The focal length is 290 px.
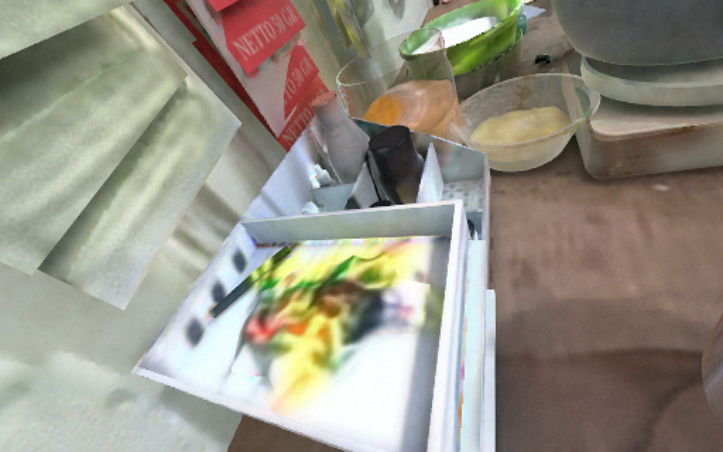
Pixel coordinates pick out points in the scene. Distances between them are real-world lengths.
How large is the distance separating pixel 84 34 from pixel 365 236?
130 mm

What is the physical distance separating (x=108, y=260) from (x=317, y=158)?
0.171 m

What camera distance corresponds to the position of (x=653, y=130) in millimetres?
186

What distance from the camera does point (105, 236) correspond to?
0.102 meters

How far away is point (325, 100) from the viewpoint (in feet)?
0.711

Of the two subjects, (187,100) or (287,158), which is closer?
(187,100)

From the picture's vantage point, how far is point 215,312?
0.154m

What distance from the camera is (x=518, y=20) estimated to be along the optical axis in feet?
1.406

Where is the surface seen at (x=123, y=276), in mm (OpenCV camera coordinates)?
(-86, 18, 105)

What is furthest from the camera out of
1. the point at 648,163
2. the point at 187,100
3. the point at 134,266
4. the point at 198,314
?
the point at 648,163

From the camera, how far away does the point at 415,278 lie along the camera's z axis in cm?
12.3

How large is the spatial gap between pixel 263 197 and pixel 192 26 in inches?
4.35

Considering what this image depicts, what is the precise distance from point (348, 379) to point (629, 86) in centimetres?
25.5

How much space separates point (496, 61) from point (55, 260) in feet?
1.409

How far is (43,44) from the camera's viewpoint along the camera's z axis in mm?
90

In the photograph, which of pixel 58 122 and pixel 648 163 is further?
pixel 648 163

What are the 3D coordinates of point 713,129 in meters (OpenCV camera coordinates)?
(0.210, -0.058, 0.173)

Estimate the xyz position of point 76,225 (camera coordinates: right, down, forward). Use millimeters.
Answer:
(-95, 0, 97)

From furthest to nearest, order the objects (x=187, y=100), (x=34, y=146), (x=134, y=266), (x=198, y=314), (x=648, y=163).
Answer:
(x=648, y=163)
(x=198, y=314)
(x=187, y=100)
(x=134, y=266)
(x=34, y=146)

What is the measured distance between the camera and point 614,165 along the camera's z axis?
20.5 cm

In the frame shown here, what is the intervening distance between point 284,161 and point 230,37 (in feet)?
0.266

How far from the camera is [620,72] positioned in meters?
0.205
